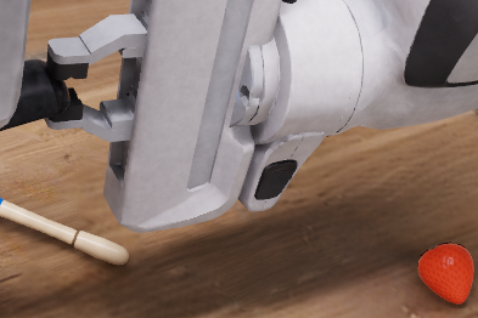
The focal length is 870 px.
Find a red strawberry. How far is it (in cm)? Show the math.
Location: (440, 261)
Opposite edges: (418, 261), (473, 279)
Apparent span = sqrt((473 - 418)**2 + (279 - 261)**2) = 58 px
Physical span ~ 4.3 cm
Depth = focal length * physical span / apparent span = 870 * 4.3 / 58 = 64.5 cm
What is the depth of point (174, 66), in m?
0.46
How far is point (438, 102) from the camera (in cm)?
51.9
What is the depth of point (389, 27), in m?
0.48
